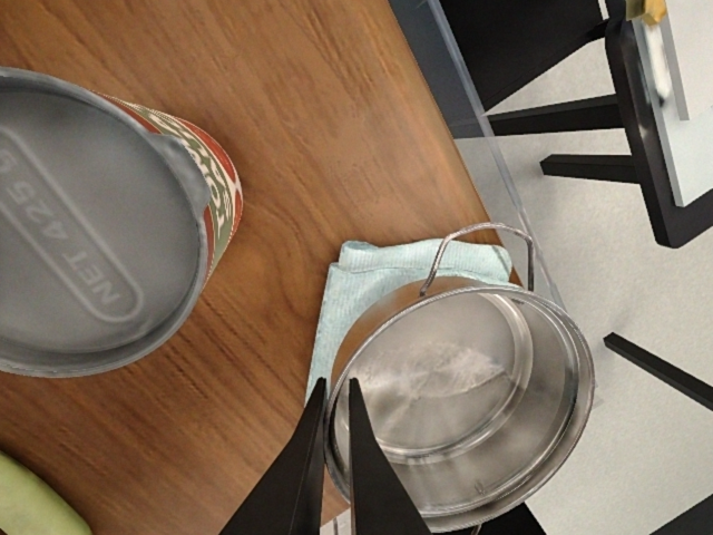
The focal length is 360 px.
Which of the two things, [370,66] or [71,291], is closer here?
[71,291]

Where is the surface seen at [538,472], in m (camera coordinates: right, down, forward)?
(0.072, 0.081, 0.141)

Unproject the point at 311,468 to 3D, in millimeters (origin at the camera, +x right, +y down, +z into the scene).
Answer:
(-12, 53, 93)

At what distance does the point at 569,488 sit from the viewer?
4.454 ft

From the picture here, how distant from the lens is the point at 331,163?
0.162 metres

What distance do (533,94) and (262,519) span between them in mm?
1020

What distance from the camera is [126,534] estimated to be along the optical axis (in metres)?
0.203

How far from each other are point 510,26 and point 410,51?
2.098 feet

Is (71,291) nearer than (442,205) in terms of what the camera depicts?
Yes

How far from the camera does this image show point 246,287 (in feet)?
0.565

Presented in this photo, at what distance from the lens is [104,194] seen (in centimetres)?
8.1

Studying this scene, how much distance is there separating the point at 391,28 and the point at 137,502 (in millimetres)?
272

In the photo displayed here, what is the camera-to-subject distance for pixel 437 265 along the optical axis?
0.356 feet

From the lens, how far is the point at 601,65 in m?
0.873

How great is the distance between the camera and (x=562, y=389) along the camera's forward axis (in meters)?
0.139

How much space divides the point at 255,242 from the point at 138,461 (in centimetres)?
13.7

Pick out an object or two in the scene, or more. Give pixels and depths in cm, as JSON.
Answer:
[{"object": "silver metal pot", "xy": [467, 360], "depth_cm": 15.3}]
